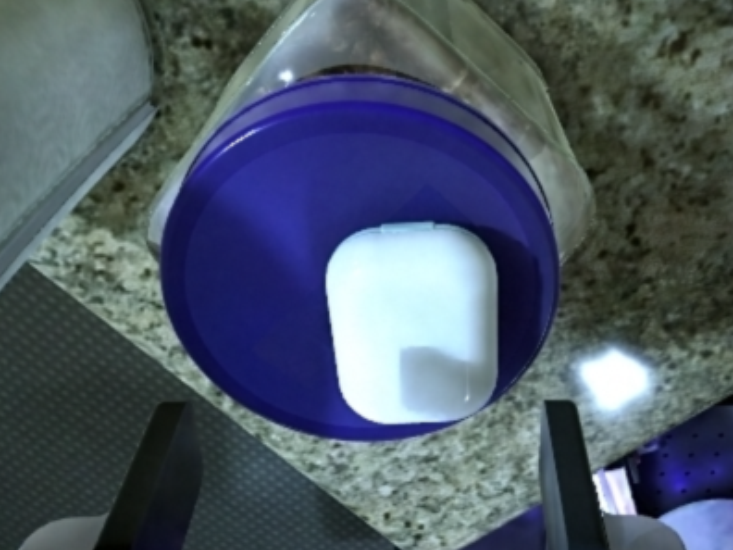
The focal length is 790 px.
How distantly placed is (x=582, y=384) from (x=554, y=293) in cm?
25.4

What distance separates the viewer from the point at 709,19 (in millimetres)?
344

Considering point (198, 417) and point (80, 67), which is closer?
point (80, 67)

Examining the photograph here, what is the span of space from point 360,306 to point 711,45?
0.808 feet

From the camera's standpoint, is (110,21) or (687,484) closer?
(110,21)

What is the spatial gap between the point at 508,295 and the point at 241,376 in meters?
0.084

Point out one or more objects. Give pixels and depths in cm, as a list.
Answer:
- white case (384, 325): 20.3 cm

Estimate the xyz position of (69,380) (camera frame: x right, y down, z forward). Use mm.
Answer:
(-632, 225, 1746)

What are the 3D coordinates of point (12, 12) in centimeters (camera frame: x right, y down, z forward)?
(-11.4, -8.5, 26.4)

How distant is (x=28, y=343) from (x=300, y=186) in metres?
1.646

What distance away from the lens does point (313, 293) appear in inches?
8.87

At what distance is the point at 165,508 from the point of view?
141 millimetres

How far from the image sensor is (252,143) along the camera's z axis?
7.97 inches

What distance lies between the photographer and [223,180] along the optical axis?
0.683 ft

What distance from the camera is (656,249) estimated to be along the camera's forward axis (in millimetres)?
407

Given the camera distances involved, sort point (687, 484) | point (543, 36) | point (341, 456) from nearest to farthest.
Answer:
point (543, 36) < point (341, 456) < point (687, 484)

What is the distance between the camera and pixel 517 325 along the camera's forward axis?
0.228 meters

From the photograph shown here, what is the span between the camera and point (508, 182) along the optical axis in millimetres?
204
